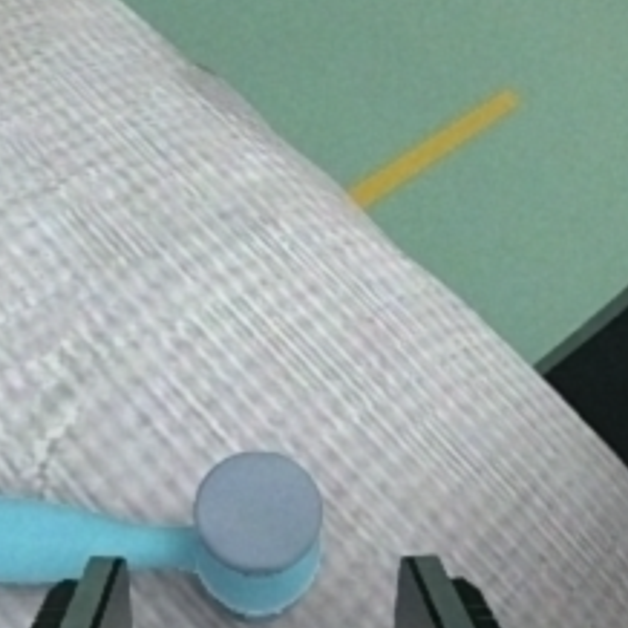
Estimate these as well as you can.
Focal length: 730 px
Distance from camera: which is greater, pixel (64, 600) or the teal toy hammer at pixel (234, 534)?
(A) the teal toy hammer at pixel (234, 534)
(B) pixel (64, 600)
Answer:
A
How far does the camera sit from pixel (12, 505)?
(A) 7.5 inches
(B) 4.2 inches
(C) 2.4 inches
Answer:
A
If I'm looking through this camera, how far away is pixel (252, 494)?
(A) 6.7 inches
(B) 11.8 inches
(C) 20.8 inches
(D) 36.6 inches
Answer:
A
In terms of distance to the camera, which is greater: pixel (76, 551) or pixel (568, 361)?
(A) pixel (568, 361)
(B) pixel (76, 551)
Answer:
A
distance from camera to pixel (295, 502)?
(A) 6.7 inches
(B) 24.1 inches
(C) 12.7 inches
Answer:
A
